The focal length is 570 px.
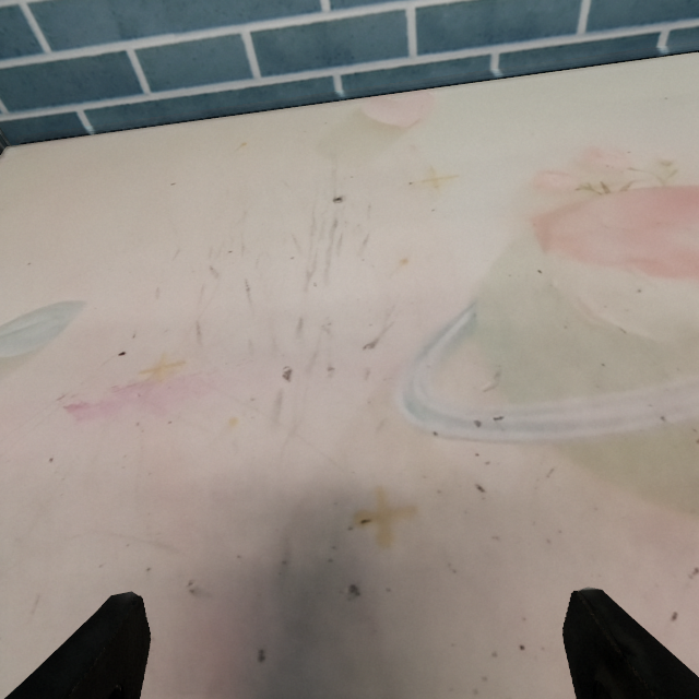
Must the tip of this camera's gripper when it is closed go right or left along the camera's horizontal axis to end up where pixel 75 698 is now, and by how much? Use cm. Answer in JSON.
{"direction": "left", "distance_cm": 3.8}

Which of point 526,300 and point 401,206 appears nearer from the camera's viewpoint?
point 526,300

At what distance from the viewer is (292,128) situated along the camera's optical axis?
411 millimetres

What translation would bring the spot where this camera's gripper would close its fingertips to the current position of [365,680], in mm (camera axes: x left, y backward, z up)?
(-3, -82, -60)

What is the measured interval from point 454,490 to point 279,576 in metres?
0.073

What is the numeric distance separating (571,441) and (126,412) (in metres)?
0.198

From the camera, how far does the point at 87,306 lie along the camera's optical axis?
0.318m

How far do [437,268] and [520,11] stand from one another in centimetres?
24.5

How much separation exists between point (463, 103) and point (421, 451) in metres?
0.278

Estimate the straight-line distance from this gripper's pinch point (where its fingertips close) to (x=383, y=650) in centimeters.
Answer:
10.2

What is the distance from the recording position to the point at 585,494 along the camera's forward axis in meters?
0.212

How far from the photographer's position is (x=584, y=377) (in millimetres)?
244

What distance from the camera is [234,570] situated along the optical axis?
0.212 metres

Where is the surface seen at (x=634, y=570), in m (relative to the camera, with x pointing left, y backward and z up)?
(-0.097, -0.193, -0.075)

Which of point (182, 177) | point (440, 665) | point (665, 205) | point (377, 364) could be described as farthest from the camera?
point (182, 177)

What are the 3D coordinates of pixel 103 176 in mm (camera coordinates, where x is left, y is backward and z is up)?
(175, -404, 123)

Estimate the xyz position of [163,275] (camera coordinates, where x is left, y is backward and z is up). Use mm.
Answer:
(107, -326, 42)

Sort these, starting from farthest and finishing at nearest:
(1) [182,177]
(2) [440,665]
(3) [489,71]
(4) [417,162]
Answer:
1. (3) [489,71]
2. (1) [182,177]
3. (4) [417,162]
4. (2) [440,665]

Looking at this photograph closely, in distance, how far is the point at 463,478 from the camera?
222 mm

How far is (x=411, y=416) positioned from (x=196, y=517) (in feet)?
0.319

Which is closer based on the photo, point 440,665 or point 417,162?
point 440,665

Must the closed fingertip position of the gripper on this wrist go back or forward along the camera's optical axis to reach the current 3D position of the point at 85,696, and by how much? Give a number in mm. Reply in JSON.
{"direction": "back", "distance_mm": 24}

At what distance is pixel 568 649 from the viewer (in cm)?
10.0

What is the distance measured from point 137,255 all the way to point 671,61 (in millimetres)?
385

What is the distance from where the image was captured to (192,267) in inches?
12.88

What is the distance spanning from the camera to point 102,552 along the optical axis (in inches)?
8.81

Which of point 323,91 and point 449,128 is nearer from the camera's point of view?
point 449,128
